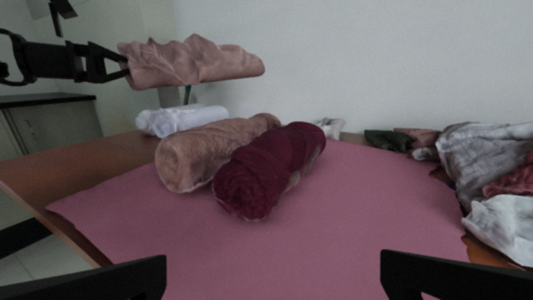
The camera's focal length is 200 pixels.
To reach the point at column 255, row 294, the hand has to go left.
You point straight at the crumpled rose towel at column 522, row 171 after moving 15.3 in to the right and 0.5 in up.
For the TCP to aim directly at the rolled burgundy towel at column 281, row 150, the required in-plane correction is 1.0 in to the right and 1.7 in up.
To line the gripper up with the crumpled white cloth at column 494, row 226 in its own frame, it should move 11.8 in to the right and 2.2 in down.
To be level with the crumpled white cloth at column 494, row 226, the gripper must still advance 7.2 in.
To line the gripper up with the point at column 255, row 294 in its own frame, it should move 0.5 in to the left and 4.1 in down.
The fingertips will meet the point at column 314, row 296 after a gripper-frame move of 1.8 in to the right, 4.1 in down and 4.8 in forward.
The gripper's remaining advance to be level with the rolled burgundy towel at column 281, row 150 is 11.3 in.
